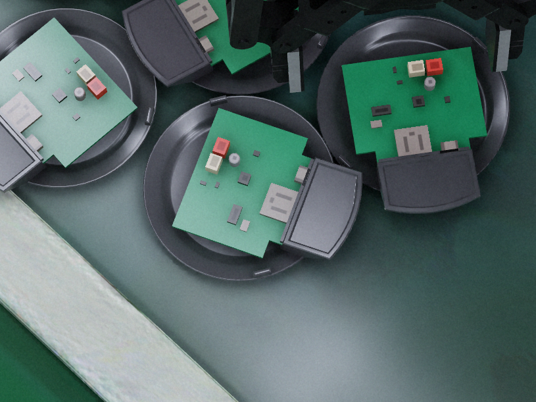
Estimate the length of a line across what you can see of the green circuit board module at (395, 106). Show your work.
True size ≈ 8.9 cm
Endpoints: (321, 76), (499, 149)
Apparent size = √((499 - 321)² + (149 - 76)²) = 192 px
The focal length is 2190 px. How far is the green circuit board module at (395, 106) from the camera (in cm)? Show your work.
Depth = focal length × true size / apparent size = 2190 × 8.9 / 192 = 101.5 cm
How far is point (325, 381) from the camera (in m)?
0.983
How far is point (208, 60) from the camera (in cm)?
101.6
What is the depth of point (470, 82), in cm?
100.9
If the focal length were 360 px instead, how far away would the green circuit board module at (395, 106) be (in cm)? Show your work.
Depth = focal length × true size / apparent size = 360 × 8.9 / 192 = 16.7 cm
